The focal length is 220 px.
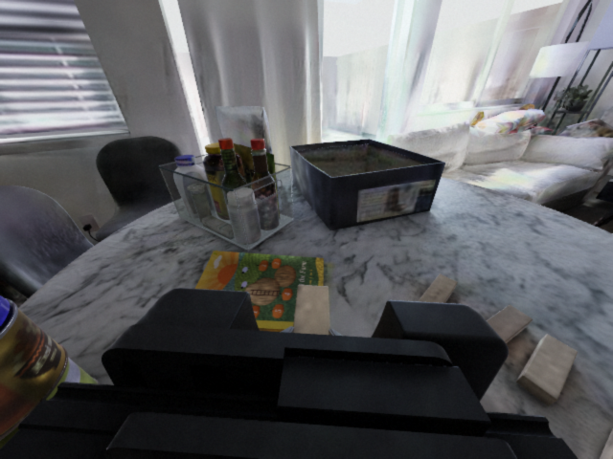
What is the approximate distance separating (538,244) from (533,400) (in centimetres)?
32.8

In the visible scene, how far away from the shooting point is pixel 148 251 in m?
0.423

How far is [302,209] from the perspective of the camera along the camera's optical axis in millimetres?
552

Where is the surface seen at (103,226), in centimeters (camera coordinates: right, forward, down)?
(-97.4, 105.2, -1.6)

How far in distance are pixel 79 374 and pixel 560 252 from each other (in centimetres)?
69.5

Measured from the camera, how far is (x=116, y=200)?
121.3cm

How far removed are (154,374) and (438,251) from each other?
17.80 inches

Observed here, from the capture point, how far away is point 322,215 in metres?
0.492

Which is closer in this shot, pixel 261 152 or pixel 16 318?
pixel 16 318

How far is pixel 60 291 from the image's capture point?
341 millimetres

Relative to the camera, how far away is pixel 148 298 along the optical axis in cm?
32.4

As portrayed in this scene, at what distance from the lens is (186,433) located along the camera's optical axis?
0.026 m

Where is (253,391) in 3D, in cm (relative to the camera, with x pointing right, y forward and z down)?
(-1.0, 4.3, 3.2)

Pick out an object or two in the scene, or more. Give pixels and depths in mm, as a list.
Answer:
- condiment caddy (251,224): 396 mm
- wooden block (310,316): 155 mm
- black box (399,176): 449 mm
- sauce bottle (262,163): 398 mm

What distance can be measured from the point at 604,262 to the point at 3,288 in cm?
191.7

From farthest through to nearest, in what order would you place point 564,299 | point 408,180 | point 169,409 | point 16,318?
point 408,180
point 564,299
point 16,318
point 169,409

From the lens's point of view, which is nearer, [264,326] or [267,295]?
[264,326]

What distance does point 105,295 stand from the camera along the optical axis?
331 mm
